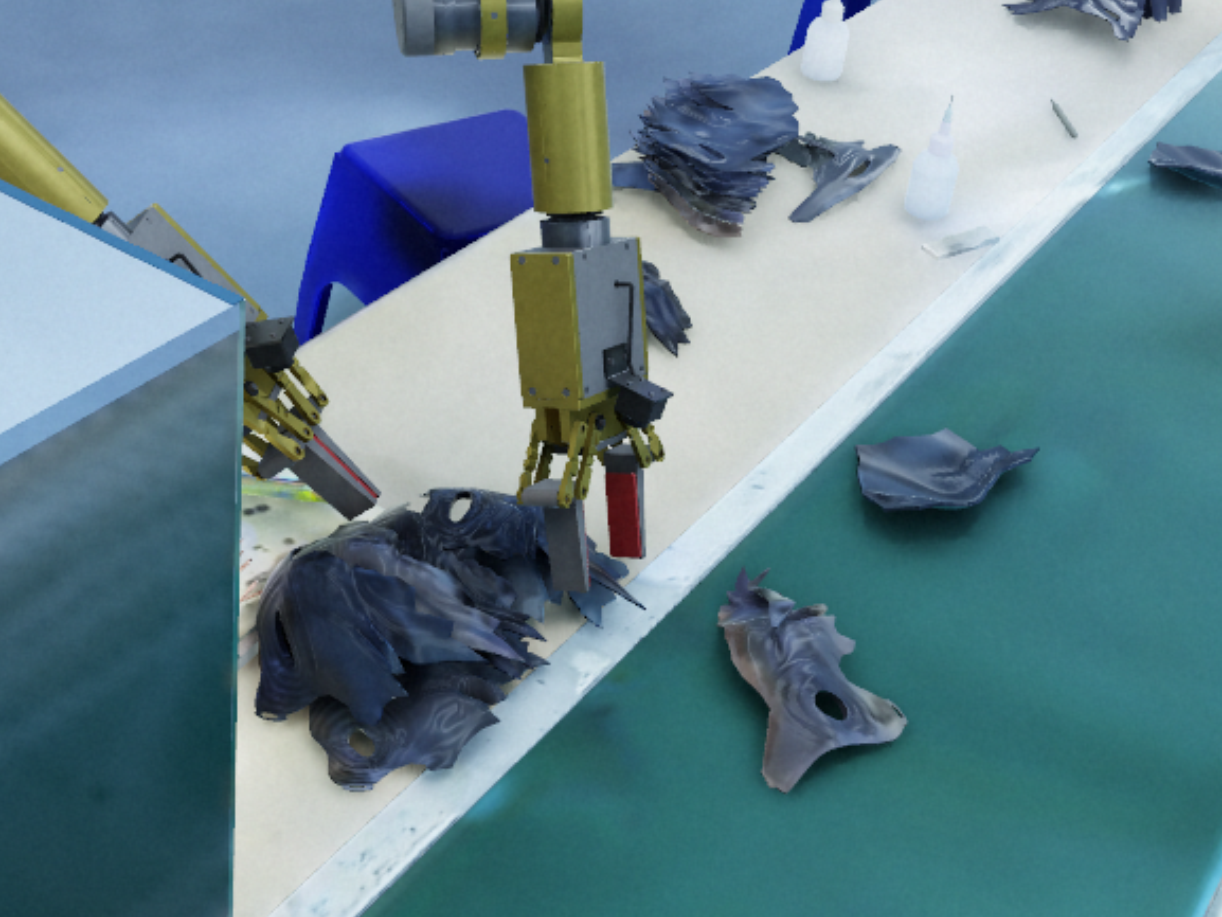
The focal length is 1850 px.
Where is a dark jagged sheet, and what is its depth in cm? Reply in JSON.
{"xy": [966, 471], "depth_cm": 139.1}
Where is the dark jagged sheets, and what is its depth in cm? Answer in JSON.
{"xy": [346, 646], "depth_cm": 106.1}
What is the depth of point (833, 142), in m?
1.760
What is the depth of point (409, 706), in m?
1.069
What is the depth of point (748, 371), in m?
1.446
